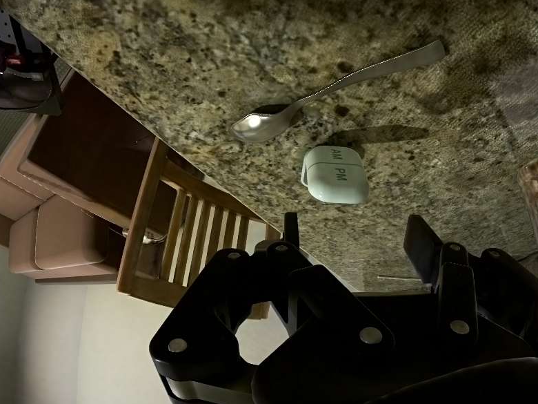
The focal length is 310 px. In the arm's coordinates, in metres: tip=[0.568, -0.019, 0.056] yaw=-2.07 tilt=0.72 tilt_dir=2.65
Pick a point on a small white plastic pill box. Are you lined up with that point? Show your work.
Small white plastic pill box: pixel (321, 179)
Where the gripper would land if lowered vertically: (339, 103)
Offset right in the image ≈ -0.015 m
Offset up in the image ≈ -0.019 m
Image right, in the arm's axes = (cos(yaw), sin(yaw)) = (cos(-2.07), sin(-2.07)) = (-0.479, -0.878)
Image up, in the arm's axes = (-sin(yaw), cos(yaw)) = (0.878, -0.479)
Move = offset right · image right + offset up · image up = -0.015 · (-0.479, -0.878) + (-0.019) · (0.878, -0.479) = (-0.009, 0.022) m
Target = tip + move = (0.568, -0.019) + (-0.009, 0.022) = (0.559, 0.003) m
Length of the move = √((-0.009)² + 0.022²) = 0.024 m
Lined up (within 0.02 m)? 0.024 ≥ 0.02, so no
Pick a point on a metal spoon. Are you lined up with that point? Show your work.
Metal spoon: pixel (260, 122)
Where the gripper would land if lowered vertically: (339, 103)
Offset right in the image ≈ -0.058 m
Offset up in the image ≈ -0.009 m
Image right, in the arm's axes = (cos(yaw), sin(yaw)) = (cos(-2.07), sin(-2.07)) = (-0.479, -0.878)
Image up, in the arm's axes = (-sin(yaw), cos(yaw)) = (0.878, -0.479)
Move = offset right · image right + offset up · image up = -0.058 · (-0.479, -0.878) + (-0.009) · (0.878, -0.479) = (0.020, 0.055) m
Target = tip + move = (0.568, -0.019) + (0.020, 0.055) = (0.588, 0.036) m
Length of the move = √(0.020² + 0.055²) = 0.059 m
Lined up (within 0.02 m)? 0.059 ≥ 0.02, so no
